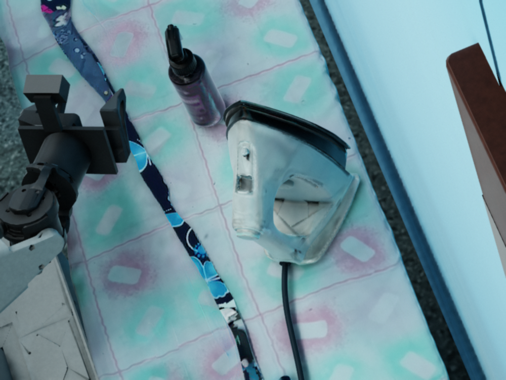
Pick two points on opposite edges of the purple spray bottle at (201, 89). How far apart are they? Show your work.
Actual span ≈ 4.3 cm
Endpoints: (181, 100), (214, 83)
Apparent span = sqrt((214 - 181)^2 + (100 - 83)^2) = 37 px
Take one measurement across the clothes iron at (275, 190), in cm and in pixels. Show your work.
Actual span ≈ 13.8 cm
Endpoints: (256, 242), (302, 118)
Apparent span = sqrt((302 - 256)^2 + (242 - 118)^2) = 132 px
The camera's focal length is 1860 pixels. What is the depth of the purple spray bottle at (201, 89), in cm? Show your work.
Depth = focal length * actual span / apparent span = 1860 * 4.3 / 37 = 216.2 cm
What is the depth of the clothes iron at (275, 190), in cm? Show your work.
Depth = focal length * actual span / apparent span = 1860 * 13.8 / 132 = 194.5 cm
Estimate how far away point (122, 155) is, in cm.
208.2
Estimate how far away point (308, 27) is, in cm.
224.1
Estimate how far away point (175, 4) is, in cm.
230.5
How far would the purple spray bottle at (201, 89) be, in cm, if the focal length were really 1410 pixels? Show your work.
Depth = focal length * actual span / apparent span = 1410 * 4.3 / 37 = 163.9 cm
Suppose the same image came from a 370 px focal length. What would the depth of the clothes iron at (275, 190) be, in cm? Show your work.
Depth = focal length * actual span / apparent span = 370 * 13.8 / 132 = 38.7 cm
